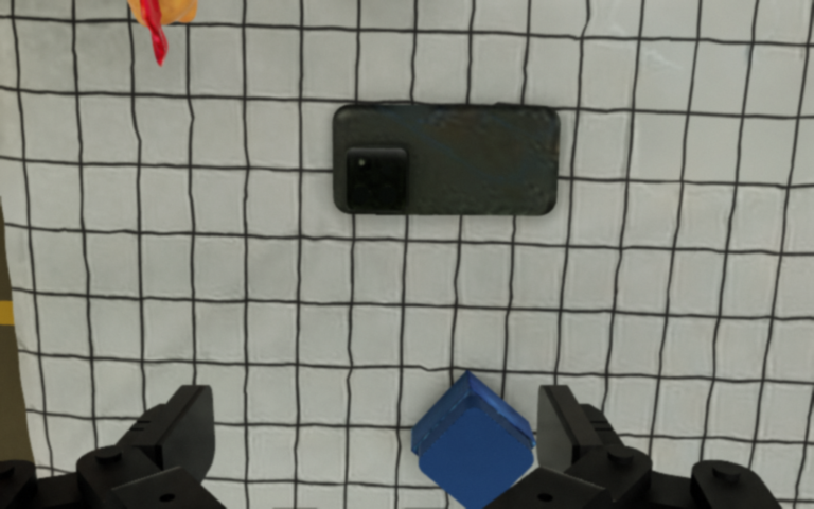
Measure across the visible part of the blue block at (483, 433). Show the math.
True span: about 7.9 cm
Edge pixels: (436, 484), (510, 406)
Span in the image = sqrt((510 - 436)^2 + (484 - 406)^2) = 108 px
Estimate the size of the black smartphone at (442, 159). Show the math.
True span: about 15.4 cm
Edge pixels: (333, 159), (558, 160)
Span in the image = sqrt((558 - 333)^2 + (160 - 159)^2) = 225 px
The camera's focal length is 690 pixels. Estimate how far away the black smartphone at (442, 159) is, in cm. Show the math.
Distance from the camera = focal length * true span / span in the image = 690 * 15.4 / 225 = 47.2 cm
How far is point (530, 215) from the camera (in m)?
0.48
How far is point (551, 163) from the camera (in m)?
0.47
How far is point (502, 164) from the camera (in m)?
0.47
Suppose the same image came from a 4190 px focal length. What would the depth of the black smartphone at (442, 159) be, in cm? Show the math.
Distance from the camera = focal length * true span / span in the image = 4190 * 15.4 / 225 = 286.8 cm
